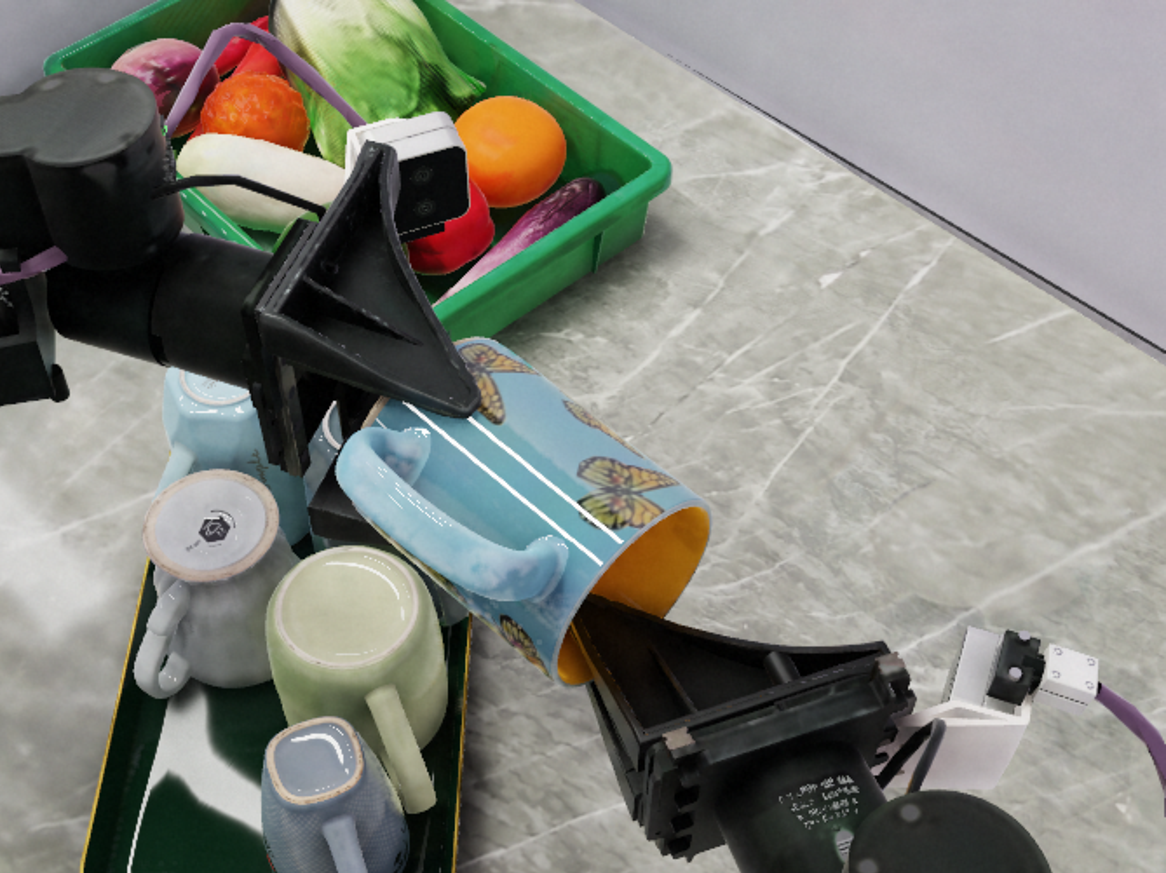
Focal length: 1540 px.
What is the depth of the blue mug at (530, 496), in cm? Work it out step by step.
Actual span ≈ 8.3 cm
Edge pixels: (449, 594), (596, 418)
Span in pixels = √((596 − 449)² + (594 − 418)²) = 229 px
Depth = focal length × actual span / span in pixels = 1540 × 8.3 / 229 = 55.8 cm
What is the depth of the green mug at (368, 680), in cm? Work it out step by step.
Actual span ≈ 8.5 cm
Edge pixels: (277, 692), (445, 671)
Span in pixels = √((445 − 277)² + (692 − 671)²) = 169 px
Depth = focal length × actual span / span in pixels = 1540 × 8.5 / 169 = 77.5 cm
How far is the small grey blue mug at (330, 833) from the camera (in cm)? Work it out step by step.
Actual span ≈ 6.7 cm
Edge pixels: (266, 855), (402, 810)
Span in pixels = √((402 − 266)² + (855 − 810)²) = 143 px
Depth = focal length × actual span / span in pixels = 1540 × 6.7 / 143 = 72.2 cm
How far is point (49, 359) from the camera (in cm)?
64.4
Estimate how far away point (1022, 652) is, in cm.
56.0
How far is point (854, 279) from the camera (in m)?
0.991
